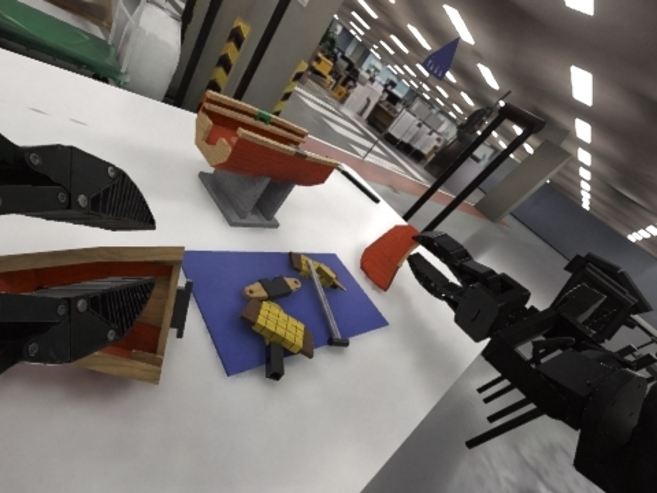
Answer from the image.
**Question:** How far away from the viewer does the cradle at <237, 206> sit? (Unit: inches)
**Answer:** Approx. 15.3 in

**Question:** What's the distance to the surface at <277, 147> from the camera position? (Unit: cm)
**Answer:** Approx. 33.2 cm

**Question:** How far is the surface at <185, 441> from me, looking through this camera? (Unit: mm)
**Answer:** Approx. 185 mm

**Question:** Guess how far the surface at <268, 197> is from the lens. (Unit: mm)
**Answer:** Approx. 421 mm

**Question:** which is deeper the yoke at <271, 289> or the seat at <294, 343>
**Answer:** The yoke

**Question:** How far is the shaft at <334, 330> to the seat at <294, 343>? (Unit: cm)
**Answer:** Approx. 7.4 cm

